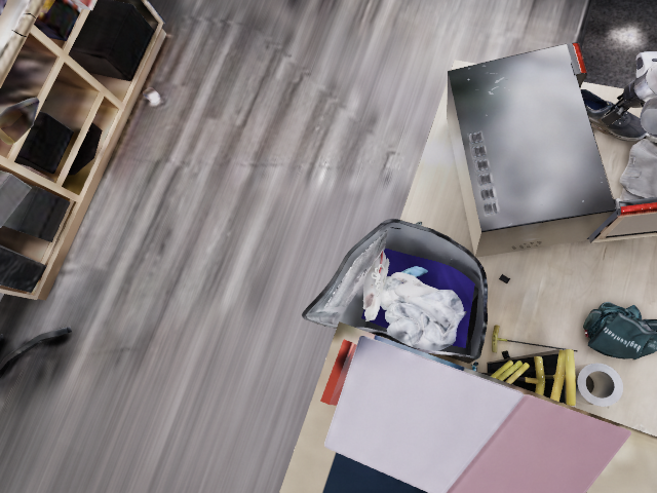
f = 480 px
(1) Based on this photo, what's the distance between the crumpled cloth at 416,326 and the dark green cloth at 629,336 (m)? Leave out the unit.
Solution: 0.60
(2) Distance of the rectangular box at 554,449 relative to the grey hollow cylinder at 608,376 (m)? Leave out the unit.
Solution: 0.55
(3) The surface at 300,192 — depth (m)? Leave out the unit.
Solution: 2.60
(4) For this photo, is the surface at 594,240 or the crumpled cloth at 416,326 closer to the camera?
Solution: crumpled cloth at 416,326
(5) Give me the range from the camera to the surface at 611,13. [m] Leave out the unit.
Solution: 2.48
(6) depth from camera for the dark green cloth at 629,336
[m] Leave out the unit.
Solution: 1.26
(7) How much distance separates the camera from the grey hollow cylinder at 608,376 (m)? Leave out the unit.
Solution: 1.17
(8) Quick one: depth of the surface at 495,392 (m)? Leave out the unit.
Solution: 0.78
